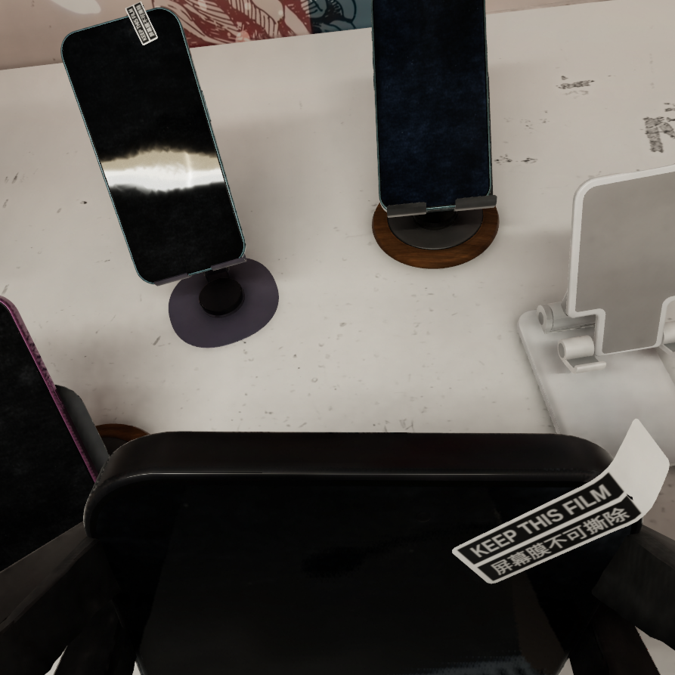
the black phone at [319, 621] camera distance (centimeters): 7.6
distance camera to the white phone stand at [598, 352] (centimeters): 29.1
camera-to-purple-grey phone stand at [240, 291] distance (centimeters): 39.5
